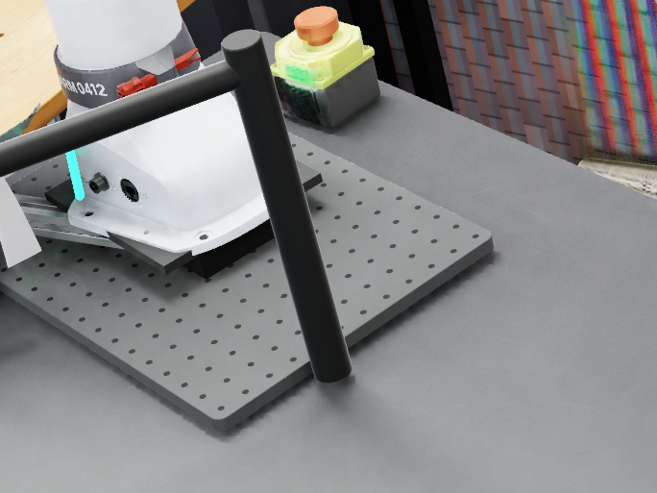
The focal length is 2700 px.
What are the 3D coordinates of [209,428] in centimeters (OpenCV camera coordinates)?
(-9.6, 14.7, 218.2)

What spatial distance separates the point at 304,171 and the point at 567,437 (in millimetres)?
425

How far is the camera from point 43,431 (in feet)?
7.311

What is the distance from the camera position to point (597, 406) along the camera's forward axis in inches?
82.40

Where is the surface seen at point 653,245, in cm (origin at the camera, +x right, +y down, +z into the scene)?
(27.2, -0.1, 225.6)

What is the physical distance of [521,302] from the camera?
2.231 meters

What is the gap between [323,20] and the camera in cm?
249.3

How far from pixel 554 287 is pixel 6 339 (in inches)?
19.09

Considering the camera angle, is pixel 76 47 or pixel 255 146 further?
pixel 76 47

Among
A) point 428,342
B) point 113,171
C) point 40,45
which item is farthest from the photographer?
point 40,45

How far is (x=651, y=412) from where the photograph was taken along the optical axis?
207.2 cm

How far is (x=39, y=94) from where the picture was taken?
2752 millimetres

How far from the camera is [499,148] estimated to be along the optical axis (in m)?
2.435

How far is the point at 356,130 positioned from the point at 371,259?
250 mm

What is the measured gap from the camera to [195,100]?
2.026 meters

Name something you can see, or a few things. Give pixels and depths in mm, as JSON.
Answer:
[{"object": "emergency stop button", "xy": [310, 86], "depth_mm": 2511}]

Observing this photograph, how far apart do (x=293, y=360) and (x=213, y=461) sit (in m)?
0.115

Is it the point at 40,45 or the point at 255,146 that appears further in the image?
the point at 40,45
